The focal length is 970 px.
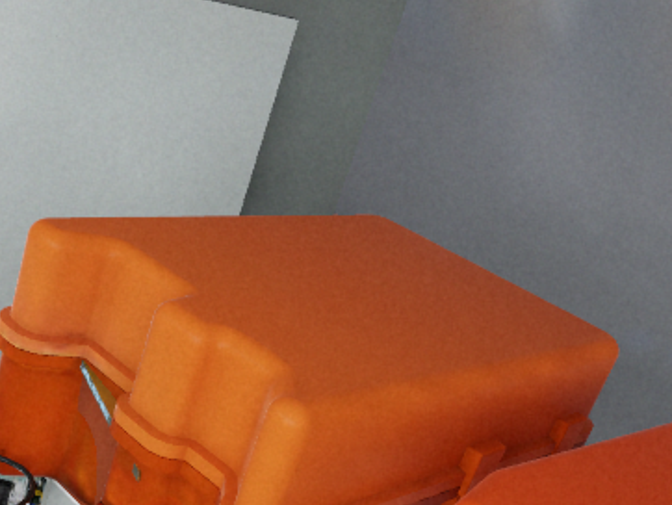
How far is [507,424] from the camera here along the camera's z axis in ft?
2.830

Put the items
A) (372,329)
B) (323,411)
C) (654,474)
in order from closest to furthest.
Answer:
(323,411)
(654,474)
(372,329)

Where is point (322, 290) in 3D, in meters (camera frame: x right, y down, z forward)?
(-0.013, 0.034, 0.847)

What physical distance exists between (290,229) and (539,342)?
26.6 cm

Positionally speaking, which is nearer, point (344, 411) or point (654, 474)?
point (344, 411)

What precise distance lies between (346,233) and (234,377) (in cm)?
38.2

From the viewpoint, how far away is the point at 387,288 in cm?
91.1

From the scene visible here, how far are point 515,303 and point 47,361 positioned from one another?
0.469m

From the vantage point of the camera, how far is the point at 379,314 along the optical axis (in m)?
0.837

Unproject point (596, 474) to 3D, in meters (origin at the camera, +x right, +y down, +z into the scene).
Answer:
(0.175, 0.151, 0.677)

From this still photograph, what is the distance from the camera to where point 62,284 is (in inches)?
30.86

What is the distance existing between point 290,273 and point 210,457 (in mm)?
213

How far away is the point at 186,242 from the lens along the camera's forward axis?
85.0 centimetres

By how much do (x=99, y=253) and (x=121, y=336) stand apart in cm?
7.2

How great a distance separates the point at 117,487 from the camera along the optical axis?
0.745 meters

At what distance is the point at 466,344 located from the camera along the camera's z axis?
2.750ft

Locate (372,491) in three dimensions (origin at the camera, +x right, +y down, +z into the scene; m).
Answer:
(0.027, 0.180, 0.728)

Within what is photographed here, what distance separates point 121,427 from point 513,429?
1.164ft

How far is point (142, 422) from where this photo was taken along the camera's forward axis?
716mm

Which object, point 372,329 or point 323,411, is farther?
point 372,329

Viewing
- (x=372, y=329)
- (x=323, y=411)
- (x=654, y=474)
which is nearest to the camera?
(x=323, y=411)

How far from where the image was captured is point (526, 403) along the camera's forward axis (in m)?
0.872
